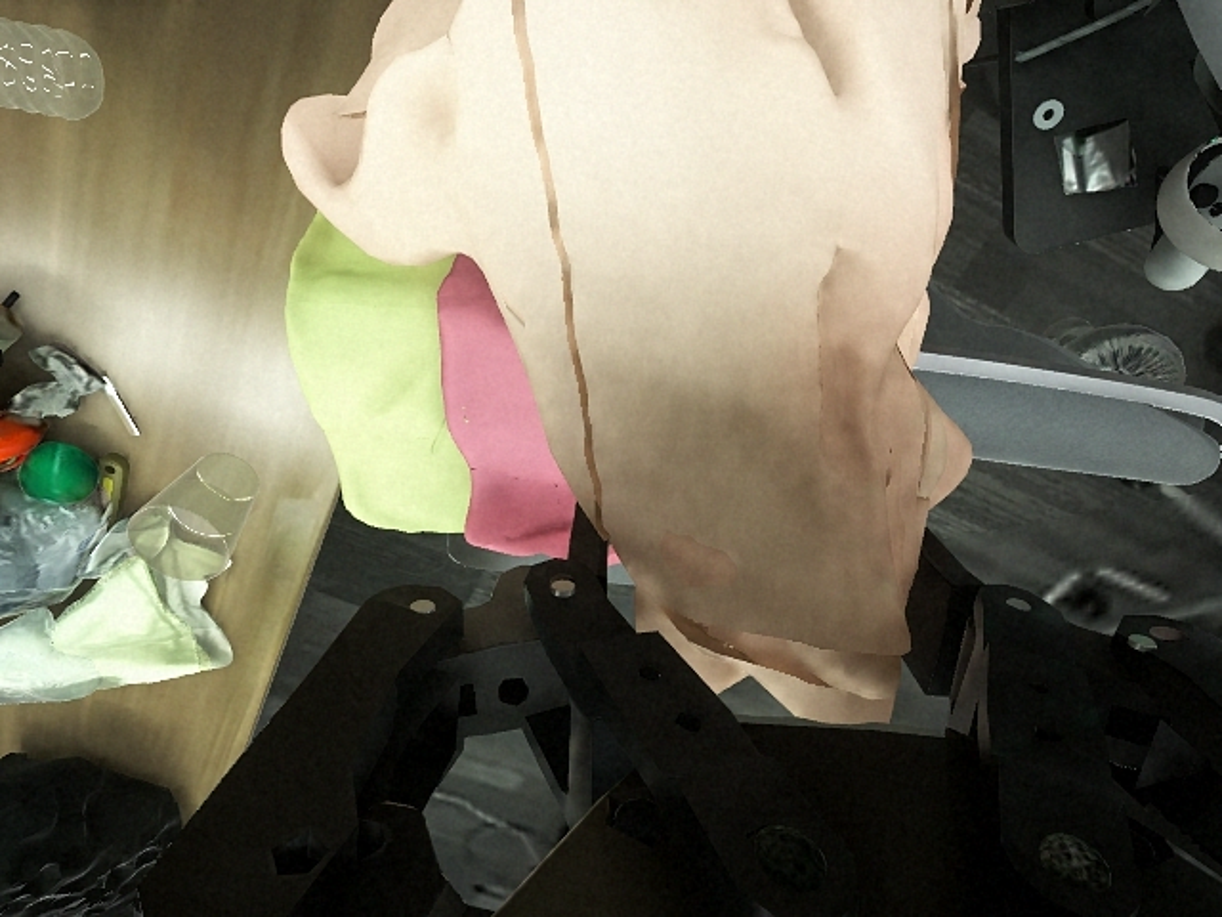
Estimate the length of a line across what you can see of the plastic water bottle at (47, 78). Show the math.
Real size ≈ 5.7 cm
Edge pixels: (41, 112), (57, 29)
Size in pixels = sqrt((57 - 41)^2 + (112 - 29)^2) = 85 px
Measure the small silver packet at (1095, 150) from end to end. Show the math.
Real size ≈ 4.8 cm
Edge pixels: (1090, 126), (1103, 190)
Size in pixels = sqrt((1103 - 1090)^2 + (190 - 126)^2) = 65 px
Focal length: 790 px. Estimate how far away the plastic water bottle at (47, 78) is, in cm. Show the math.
Distance from the camera = focal length * real size / size in pixels = 790 * 5.7 / 85 = 53.0 cm
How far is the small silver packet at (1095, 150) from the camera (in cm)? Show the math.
Distance from the camera = focal length * real size / size in pixels = 790 * 4.8 / 65 = 58.3 cm
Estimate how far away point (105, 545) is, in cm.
81.2
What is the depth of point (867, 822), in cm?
8.4
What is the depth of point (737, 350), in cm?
11.5
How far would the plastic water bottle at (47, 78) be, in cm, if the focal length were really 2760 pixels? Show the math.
Distance from the camera = focal length * real size / size in pixels = 2760 * 5.7 / 85 = 185.1 cm
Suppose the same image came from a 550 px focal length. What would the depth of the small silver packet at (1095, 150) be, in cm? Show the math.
Distance from the camera = focal length * real size / size in pixels = 550 * 4.8 / 65 = 40.6 cm
